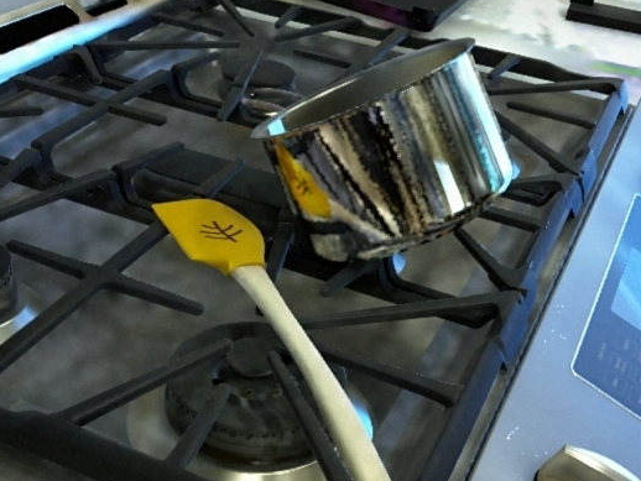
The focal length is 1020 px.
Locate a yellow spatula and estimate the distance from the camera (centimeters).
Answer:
(225,229), 72.1 centimeters

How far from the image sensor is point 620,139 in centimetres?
103.0

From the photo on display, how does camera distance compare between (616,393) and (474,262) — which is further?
(474,262)

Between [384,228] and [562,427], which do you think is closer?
[562,427]

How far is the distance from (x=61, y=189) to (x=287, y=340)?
9.58 inches

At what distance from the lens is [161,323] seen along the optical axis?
2.482ft

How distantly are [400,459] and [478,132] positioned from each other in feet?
0.72

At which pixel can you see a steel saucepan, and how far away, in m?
(364, 166), 0.659 m

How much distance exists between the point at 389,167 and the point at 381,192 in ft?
0.06

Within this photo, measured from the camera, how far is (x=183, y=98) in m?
1.00

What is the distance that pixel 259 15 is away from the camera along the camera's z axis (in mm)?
1307

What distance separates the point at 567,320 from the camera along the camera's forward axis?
0.71 meters

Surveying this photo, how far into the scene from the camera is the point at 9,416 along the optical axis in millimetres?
543

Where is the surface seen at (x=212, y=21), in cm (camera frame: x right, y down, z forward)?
(-13.1, -26.4, 123.3)

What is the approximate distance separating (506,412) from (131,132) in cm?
56.9

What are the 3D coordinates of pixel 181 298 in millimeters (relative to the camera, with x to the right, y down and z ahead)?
(-89, 37, 651)

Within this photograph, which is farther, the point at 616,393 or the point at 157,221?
the point at 157,221

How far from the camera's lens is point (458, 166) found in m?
0.67

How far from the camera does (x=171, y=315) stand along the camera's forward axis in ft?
2.51
